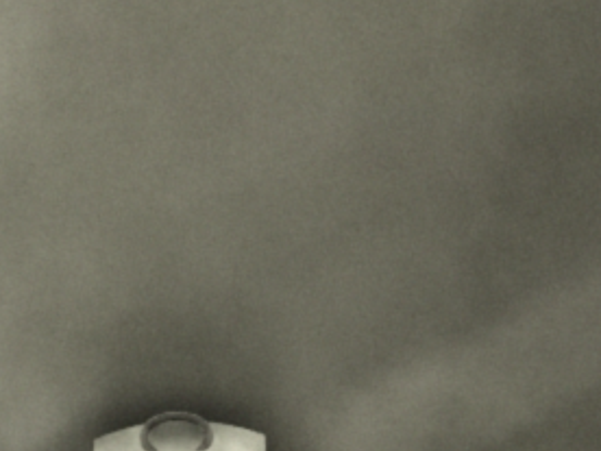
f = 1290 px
Which one is deeper in the image, the spot at pixel (103, 40) or the spot at pixel (277, 369)?
the spot at pixel (277, 369)
What is the direct line distance between the spot at pixel (277, 369) and the spot at pixel (536, 96)?
about 3.7 cm
distance from camera to the spot at pixel (57, 301)?
about 12.0 cm
Camera-to-spot at pixel (316, 399) range?
about 12.9 cm
What's the length of the vector from the spot at pixel (316, 399) to the spot at pixel (142, 356)?
about 1.8 cm
At what distance from the camera does the spot at pixel (142, 356) appear?
about 12.4 cm
